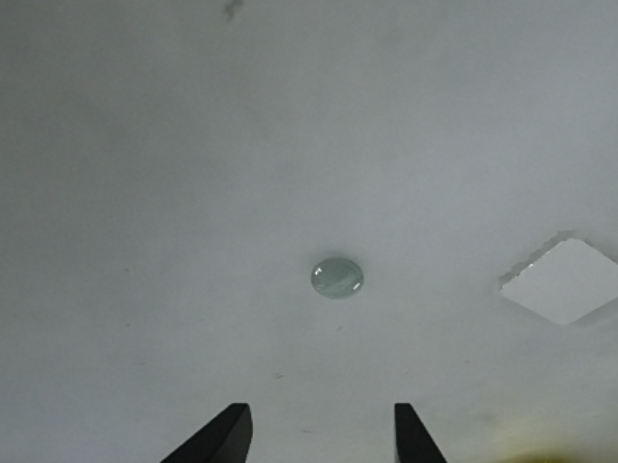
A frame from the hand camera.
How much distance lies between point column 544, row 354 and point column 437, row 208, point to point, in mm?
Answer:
My estimate is 102 mm.
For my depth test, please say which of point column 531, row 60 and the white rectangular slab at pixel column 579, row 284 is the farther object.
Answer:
The white rectangular slab at pixel column 579, row 284 is more distant.
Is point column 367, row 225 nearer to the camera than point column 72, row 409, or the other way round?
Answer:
Point column 367, row 225 is nearer the lens.
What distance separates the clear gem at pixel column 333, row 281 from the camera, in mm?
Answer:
It's 131 mm away.
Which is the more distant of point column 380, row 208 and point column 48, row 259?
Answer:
Probably point column 48, row 259.
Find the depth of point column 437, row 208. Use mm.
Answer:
It's 113 mm away.
